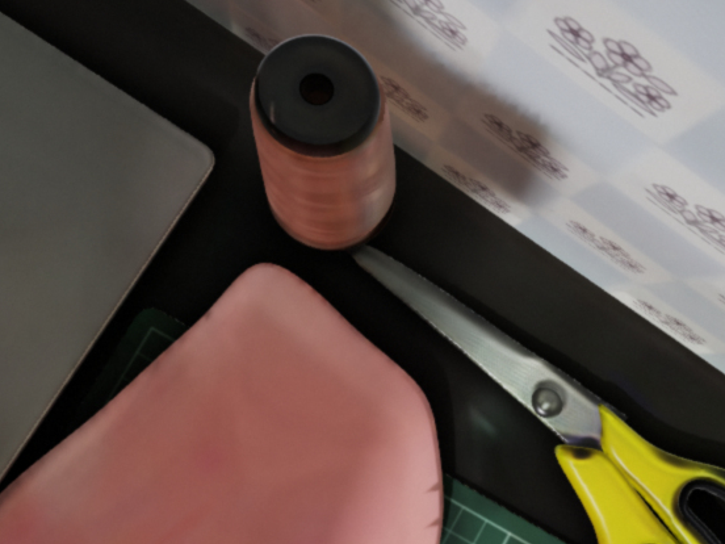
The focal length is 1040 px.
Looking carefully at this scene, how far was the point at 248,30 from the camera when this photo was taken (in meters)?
0.378

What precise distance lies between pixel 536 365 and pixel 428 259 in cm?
5.7

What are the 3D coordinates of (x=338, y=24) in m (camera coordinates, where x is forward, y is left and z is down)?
(0.309, 0.007, -0.073)

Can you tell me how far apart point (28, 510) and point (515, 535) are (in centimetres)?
17.0

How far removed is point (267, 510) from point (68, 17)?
192 mm

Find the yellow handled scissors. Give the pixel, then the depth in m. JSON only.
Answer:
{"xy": [595, 468], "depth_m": 0.378}

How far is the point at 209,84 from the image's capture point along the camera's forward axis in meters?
0.393

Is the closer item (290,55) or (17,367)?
(290,55)

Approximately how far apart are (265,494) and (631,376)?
0.144 meters

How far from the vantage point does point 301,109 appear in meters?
0.267

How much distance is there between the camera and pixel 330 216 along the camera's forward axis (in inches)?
12.91

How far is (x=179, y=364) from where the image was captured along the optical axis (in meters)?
0.368

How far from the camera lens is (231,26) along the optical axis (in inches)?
15.25

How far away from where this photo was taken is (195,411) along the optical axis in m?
0.362

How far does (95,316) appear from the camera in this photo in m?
0.368

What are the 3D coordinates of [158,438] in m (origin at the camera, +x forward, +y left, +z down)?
(0.362, 0.068, 0.056)
